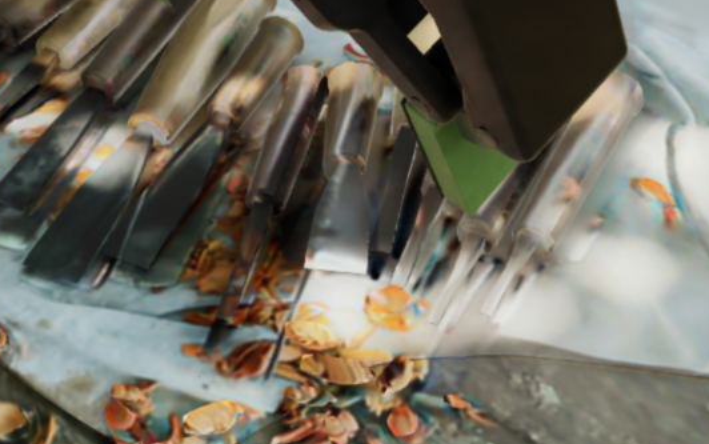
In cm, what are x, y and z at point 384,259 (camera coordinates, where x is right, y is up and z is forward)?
(1.7, -2.1, 72.0)

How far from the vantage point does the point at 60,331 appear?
0.68 m

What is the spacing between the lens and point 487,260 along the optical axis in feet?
2.37

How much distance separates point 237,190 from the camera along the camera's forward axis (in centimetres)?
75.6

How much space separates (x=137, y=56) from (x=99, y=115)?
0.143ft

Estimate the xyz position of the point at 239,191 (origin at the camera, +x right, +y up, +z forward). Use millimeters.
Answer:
(-67, 18, 755)

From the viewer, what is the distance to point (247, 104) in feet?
2.56

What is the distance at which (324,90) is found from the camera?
787mm

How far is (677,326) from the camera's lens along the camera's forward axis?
691 millimetres

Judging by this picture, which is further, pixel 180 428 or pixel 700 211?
pixel 700 211

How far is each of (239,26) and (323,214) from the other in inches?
6.36

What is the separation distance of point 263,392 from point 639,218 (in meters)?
0.24

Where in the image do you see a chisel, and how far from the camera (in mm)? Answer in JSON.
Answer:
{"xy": [287, 151], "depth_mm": 744}

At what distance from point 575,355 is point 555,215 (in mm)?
80

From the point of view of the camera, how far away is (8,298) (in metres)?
0.70

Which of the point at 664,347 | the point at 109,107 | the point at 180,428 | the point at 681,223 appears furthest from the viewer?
the point at 109,107

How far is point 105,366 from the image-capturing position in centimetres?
66.6

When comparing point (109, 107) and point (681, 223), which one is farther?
point (109, 107)
